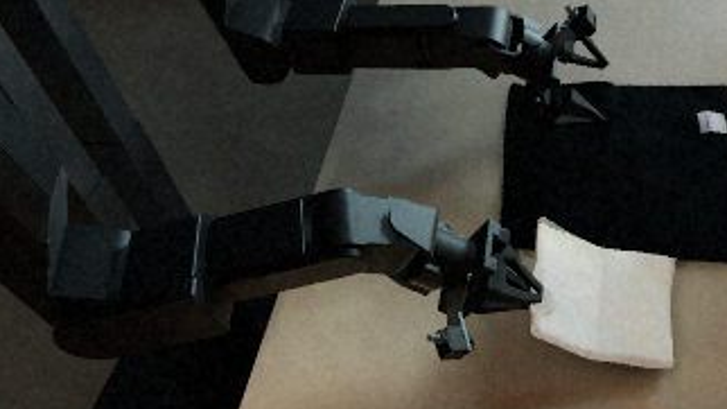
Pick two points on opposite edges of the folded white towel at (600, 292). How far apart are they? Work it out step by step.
True size ≈ 14.9 cm
Edge pixels: (541, 284), (670, 303)
Apparent size = √((670 − 541)² + (303 − 284)²) = 130 px
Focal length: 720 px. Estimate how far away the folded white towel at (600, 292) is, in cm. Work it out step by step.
Distance from the camera = focal length × true size ÷ apparent size = 720 × 14.9 ÷ 130 = 82.5 cm
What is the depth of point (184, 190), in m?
2.117
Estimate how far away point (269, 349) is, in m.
0.845
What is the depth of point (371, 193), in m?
0.989
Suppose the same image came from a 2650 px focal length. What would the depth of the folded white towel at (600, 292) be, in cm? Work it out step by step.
Distance from the camera = focal length × true size ÷ apparent size = 2650 × 14.9 ÷ 130 = 303.7 cm
